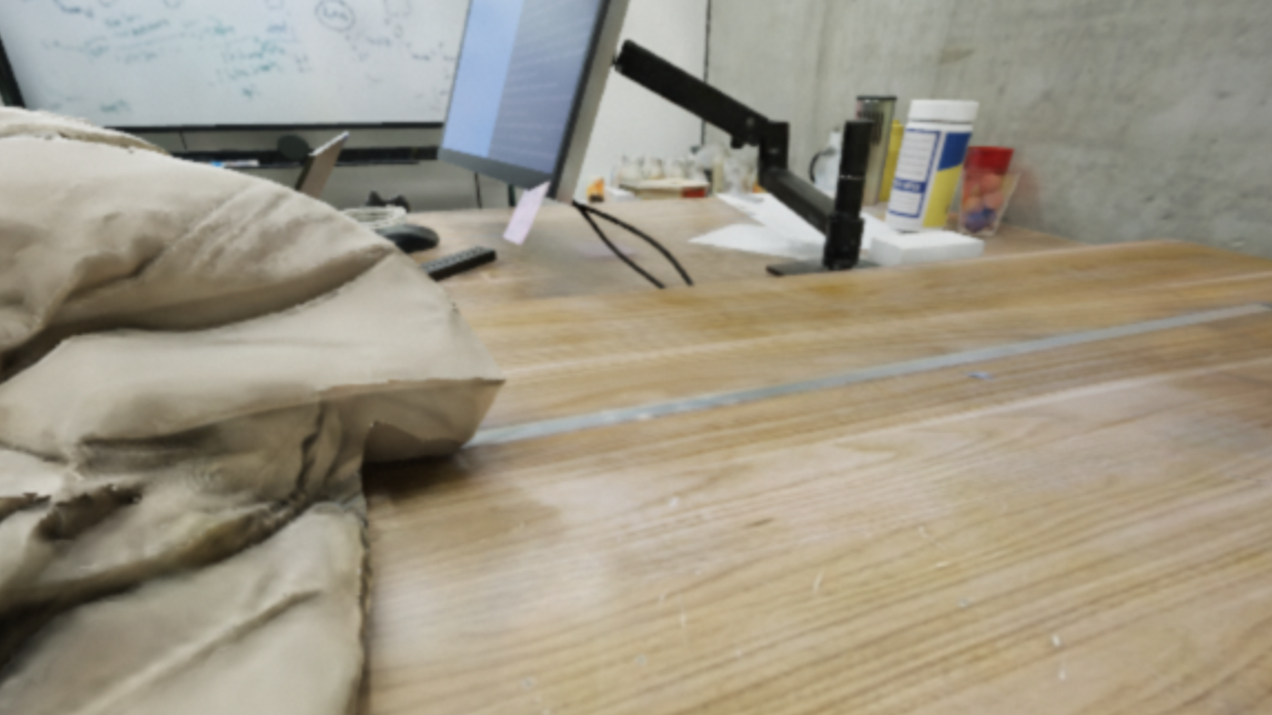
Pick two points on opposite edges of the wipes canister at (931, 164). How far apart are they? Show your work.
Physical span ≈ 10.5 cm
Edge pixels: (899, 157), (961, 171)
Apparent span = sqrt((961 - 899)^2 + (171 - 157)^2) = 64 px
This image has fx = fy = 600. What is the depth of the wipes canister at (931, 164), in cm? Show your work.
Depth = focal length * physical span / apparent span = 600 * 10.5 / 64 = 98.4 cm
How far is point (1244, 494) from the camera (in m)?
0.343
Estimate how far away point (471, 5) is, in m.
1.049
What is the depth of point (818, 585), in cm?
28.1
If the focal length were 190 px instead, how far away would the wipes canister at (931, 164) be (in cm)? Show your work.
Depth = focal length * physical span / apparent span = 190 * 10.5 / 64 = 31.2 cm
